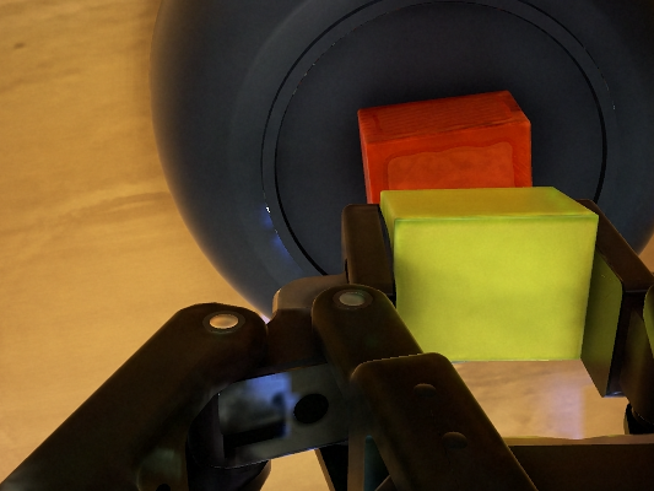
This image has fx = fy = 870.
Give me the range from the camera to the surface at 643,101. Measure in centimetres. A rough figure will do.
22 cm.

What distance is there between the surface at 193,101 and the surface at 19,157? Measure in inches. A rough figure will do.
4 in.

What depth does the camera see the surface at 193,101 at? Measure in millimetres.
224 mm.

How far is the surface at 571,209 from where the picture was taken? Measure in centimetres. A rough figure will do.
15 cm.

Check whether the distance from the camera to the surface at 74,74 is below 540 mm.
Yes.

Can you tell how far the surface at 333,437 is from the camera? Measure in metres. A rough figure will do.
0.13 m.

